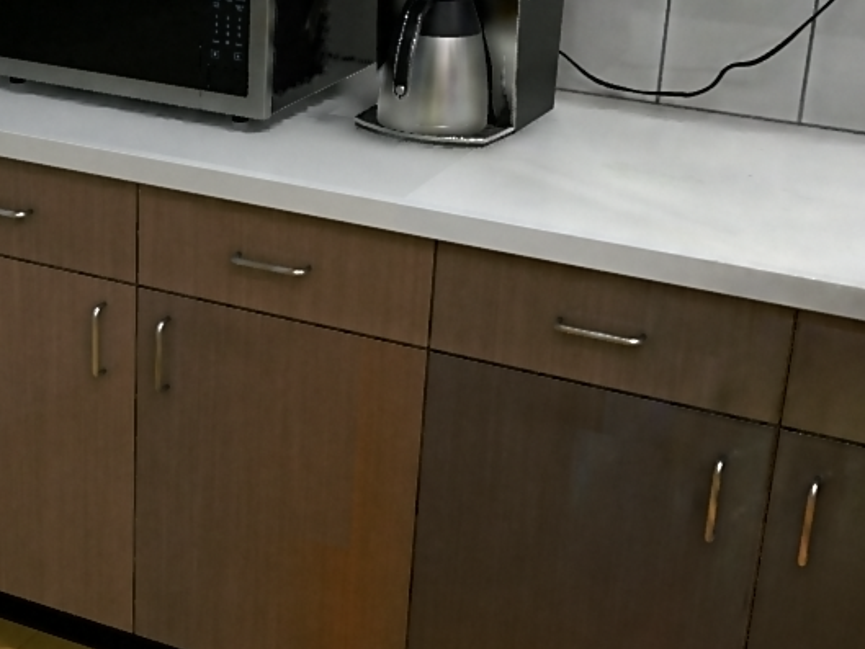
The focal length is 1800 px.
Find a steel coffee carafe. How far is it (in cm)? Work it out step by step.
Position in the image: (445, 51)
Edge pixels: (385, 56), (485, 56)
Size in the image = 485 − 385 = 100 px
True size ≈ 13.3 cm
Depth = focal length × true size ÷ size in the image = 1800 × 13.3 ÷ 100 = 239.4 cm
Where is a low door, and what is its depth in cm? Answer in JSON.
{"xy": [231, 556], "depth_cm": 253.4}
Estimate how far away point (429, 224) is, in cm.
218.7
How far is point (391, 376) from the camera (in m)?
2.31
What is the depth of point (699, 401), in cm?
211.9
